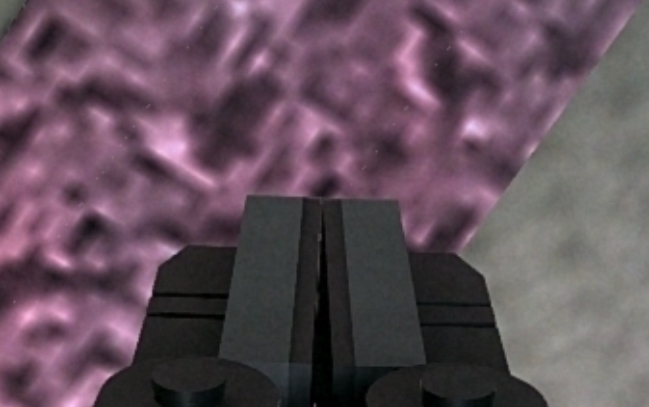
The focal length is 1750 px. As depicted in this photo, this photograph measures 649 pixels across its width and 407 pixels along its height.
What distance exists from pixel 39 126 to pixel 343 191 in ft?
0.114

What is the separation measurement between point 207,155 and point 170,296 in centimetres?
4.2

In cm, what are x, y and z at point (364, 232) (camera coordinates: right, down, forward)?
(0.3, 0.2, 14.6)

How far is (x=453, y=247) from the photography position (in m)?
0.198

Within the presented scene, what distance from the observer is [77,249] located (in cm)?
18.2

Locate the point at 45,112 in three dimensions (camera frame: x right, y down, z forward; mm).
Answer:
(-28, -9, 175)

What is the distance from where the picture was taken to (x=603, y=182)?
0.205m

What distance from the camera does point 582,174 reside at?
0.667 feet

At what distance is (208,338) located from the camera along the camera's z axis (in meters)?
0.135

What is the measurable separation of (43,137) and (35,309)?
1.9 cm

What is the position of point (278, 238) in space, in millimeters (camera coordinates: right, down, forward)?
(-4, 3, 144)

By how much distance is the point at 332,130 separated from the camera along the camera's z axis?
0.187m

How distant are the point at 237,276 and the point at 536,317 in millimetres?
79

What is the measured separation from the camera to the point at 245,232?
0.476 feet

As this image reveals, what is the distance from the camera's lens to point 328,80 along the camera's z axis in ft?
0.607

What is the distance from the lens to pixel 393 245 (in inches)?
5.65
